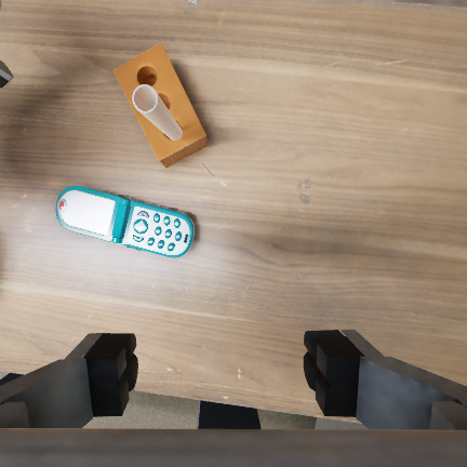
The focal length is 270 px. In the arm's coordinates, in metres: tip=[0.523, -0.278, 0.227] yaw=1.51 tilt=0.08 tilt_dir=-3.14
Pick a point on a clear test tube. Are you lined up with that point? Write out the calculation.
Clear test tube: pixel (149, 98)
Going straight down, the gripper lands at: (216, 257)
Gap right in the image ≈ -0.041 m
Gap up in the image ≈ 0.124 m
Image right, in the arm's axes = (cos(yaw), sin(yaw)) = (cos(1.51), sin(1.51)) = (0.061, 0.998)
Image up, in the arm's axes = (-sin(yaw), cos(yaw)) = (-0.998, 0.061)
Move = gap right × image right + gap up × image up = -0.041 × (0.061, 0.998) + 0.124 × (-0.998, 0.061) = (-0.126, -0.033) m
Goal = tip + move = (0.523, -0.278) + (-0.126, -0.033) = (0.397, -0.311) m
Distance to move = √((-0.126)² + (-0.033)²) = 0.130 m
Lined up (within 0.02 m)? 0.130 ≥ 0.02, so no
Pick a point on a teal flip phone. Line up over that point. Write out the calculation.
Teal flip phone: pixel (149, 221)
Going straight down, the gripper lands at: (216, 257)
Gap right in the image ≈ -0.073 m
Gap up in the image ≈ 0.045 m
Image right, in the arm's axes = (cos(yaw), sin(yaw)) = (cos(1.51), sin(1.51)) = (0.061, 0.998)
Image up, in the arm's axes = (-sin(yaw), cos(yaw)) = (-0.998, 0.061)
Move = gap right × image right + gap up × image up = -0.073 × (0.061, 0.998) + 0.045 × (-0.998, 0.061) = (-0.049, -0.070) m
Goal = tip + move = (0.523, -0.278) + (-0.049, -0.070) = (0.474, -0.348) m
Distance to move = √((-0.049)² + (-0.070)²) = 0.085 m
Already lined up (within 0.02 m)? 0.085 ≥ 0.02, so no
